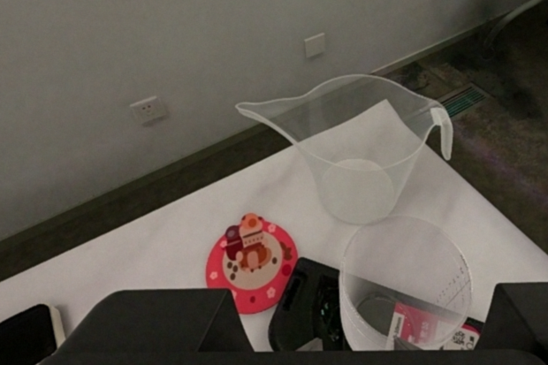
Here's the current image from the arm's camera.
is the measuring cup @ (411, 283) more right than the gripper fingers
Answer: Yes
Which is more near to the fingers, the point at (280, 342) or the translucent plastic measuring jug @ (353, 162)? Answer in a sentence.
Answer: Between the point at (280, 342) and the translucent plastic measuring jug @ (353, 162), my fingertips are closest to the point at (280, 342).
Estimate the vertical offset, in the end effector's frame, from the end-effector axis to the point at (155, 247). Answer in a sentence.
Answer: In the end effector's frame, the vertical correction needed to align with the point at (155, 247) is 14.6 centimeters down.
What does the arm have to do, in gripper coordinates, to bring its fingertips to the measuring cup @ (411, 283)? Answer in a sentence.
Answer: Using the gripper's own axes, the move from the fingertips to the measuring cup @ (411, 283) is 6.1 centimeters to the right, 10.4 centimeters down and 15.7 centimeters forward.
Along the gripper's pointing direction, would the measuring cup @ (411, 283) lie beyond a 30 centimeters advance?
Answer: No
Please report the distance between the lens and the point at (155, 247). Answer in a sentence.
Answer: The point at (155, 247) is at a depth of 44.3 centimeters.
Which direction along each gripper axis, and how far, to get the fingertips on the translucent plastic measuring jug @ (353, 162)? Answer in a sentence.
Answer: Using the gripper's own axes, the move from the fingertips to the translucent plastic measuring jug @ (353, 162) is 1.2 centimeters to the right, 7.5 centimeters down and 38.0 centimeters forward.
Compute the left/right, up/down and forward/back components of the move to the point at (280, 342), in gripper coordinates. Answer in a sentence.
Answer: In the end effector's own frame, reaching the point at (280, 342) takes a move of 6.4 centimeters to the left, 16.9 centimeters down and 14.3 centimeters forward.
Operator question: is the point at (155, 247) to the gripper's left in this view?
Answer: Yes
